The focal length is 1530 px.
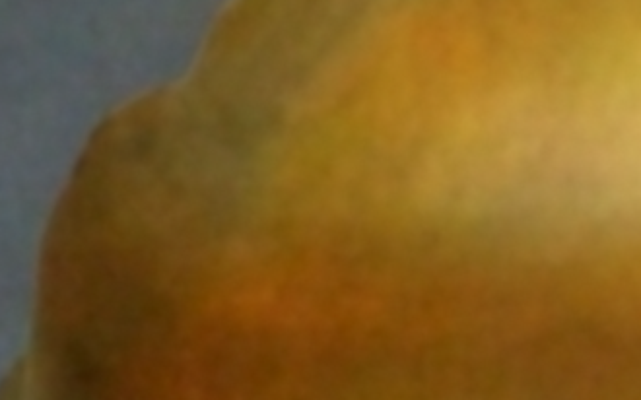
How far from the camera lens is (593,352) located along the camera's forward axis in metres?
0.083

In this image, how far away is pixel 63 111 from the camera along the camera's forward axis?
157mm

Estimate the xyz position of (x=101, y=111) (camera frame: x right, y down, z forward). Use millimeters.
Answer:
(-22, -9, 157)

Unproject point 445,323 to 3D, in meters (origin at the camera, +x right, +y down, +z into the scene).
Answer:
(0.007, 0.007, 0.083)

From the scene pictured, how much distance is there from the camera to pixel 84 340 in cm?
8.8

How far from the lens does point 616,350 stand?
0.273 ft

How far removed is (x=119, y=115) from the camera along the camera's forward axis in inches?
3.90

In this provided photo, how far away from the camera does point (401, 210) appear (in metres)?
0.084

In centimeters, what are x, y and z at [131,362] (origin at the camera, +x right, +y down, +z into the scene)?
(-1.1, 0.9, 8.6)

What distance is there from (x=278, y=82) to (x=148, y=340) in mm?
16

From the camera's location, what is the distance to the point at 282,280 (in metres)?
0.084

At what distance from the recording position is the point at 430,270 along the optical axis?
8.4 cm

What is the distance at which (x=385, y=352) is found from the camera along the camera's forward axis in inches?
3.25
